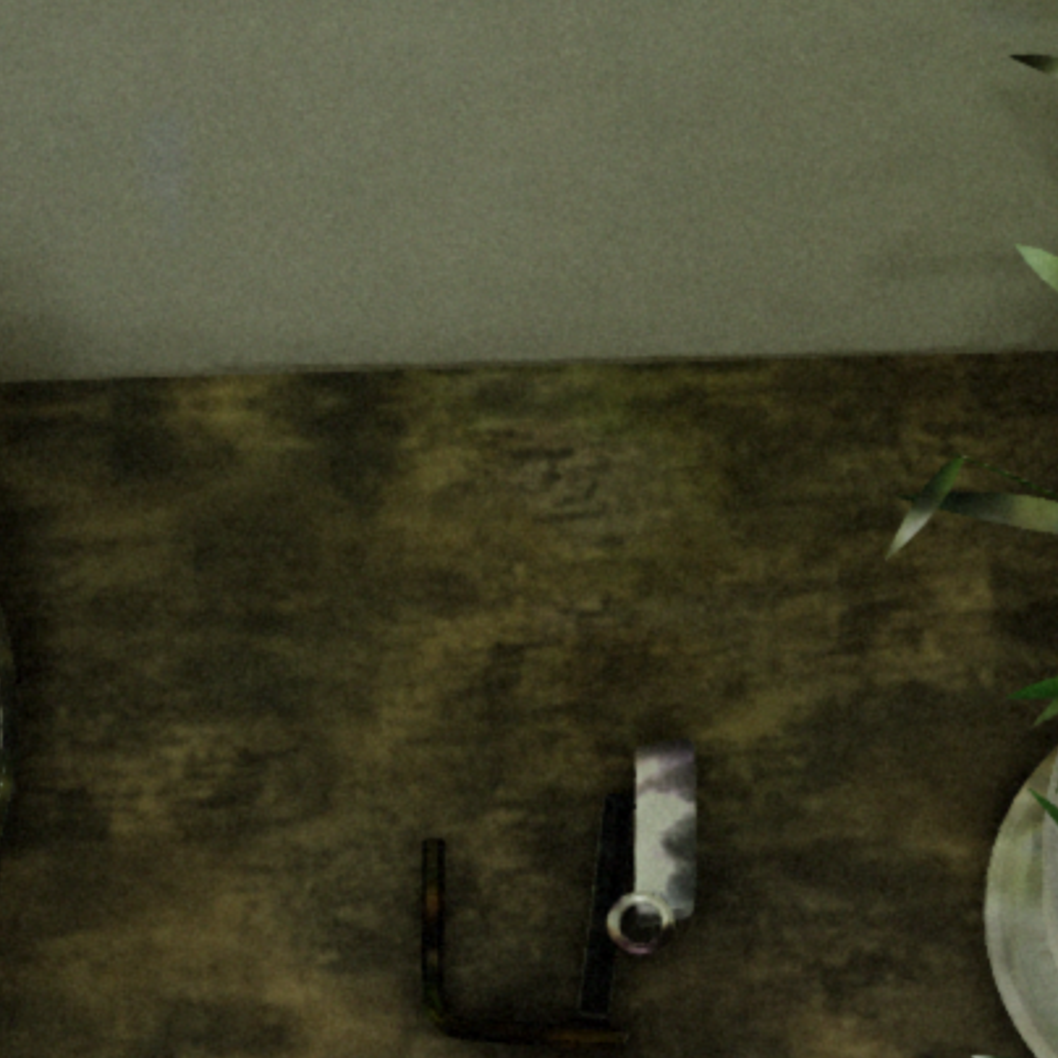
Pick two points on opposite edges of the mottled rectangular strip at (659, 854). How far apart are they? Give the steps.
True size ≈ 7.1 cm
Edges: (642, 955), (680, 738)
Size in pixels = √((680 − 642)² + (955 − 738)²) = 220 px
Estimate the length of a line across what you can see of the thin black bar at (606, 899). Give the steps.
True size ≈ 7.3 cm
Edges: (593, 1018), (619, 793)
Size in pixels = √((619 − 593)² + (1018 − 793)²) = 226 px
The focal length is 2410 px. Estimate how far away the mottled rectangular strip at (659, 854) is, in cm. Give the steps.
Distance = focal length × true size / size in pixels = 2410 × 7.1 / 220 = 77.8 cm
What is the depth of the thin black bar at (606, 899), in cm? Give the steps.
Distance = focal length × true size / size in pixels = 2410 × 7.3 / 226 = 77.8 cm
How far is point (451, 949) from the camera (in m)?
0.77
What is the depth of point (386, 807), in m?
0.79
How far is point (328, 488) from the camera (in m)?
0.82
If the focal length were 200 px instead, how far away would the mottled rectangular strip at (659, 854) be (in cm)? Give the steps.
Distance = focal length × true size / size in pixels = 200 × 7.1 / 220 = 6.5 cm
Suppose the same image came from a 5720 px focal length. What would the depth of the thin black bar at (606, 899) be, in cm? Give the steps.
Distance = focal length × true size / size in pixels = 5720 × 7.3 / 226 = 184.8 cm
